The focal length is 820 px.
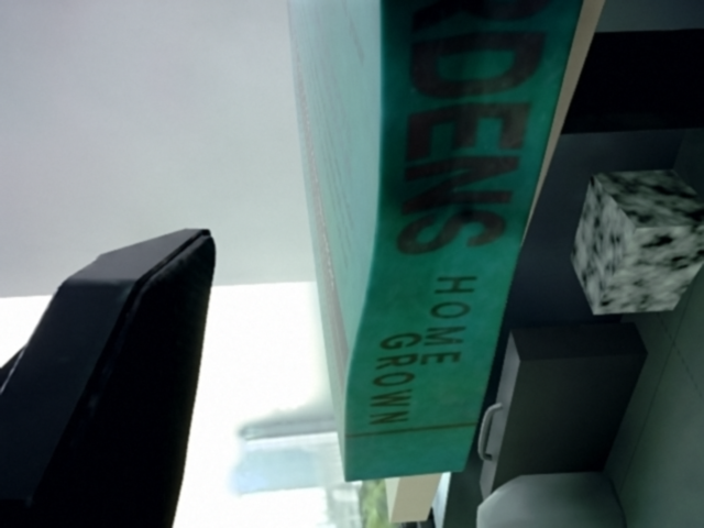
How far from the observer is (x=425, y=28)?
103mm

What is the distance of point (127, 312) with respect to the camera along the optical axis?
0.070 meters

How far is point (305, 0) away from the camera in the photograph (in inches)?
7.29

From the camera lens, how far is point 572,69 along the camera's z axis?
149mm

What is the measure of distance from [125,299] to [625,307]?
70.29 inches

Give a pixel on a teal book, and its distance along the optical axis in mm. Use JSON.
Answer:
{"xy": [431, 176], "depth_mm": 124}

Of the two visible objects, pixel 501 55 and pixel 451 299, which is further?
pixel 451 299

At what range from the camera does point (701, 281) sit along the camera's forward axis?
1637 mm

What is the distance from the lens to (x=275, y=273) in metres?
1.909

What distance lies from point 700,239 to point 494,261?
1550 mm

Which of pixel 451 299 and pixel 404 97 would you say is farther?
pixel 451 299

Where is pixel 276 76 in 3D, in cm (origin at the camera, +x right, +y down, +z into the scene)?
(-13.7, -34.0, 148.1)

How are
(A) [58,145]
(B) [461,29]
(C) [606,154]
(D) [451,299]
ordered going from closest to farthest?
(B) [461,29]
(D) [451,299]
(A) [58,145]
(C) [606,154]

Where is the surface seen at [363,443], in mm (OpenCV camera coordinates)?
(3, 43, 196)

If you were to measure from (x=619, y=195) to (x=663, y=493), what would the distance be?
0.724 metres

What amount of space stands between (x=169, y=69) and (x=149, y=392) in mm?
1455

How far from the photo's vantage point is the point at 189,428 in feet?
0.297

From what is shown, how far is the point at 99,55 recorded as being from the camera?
141.4 cm
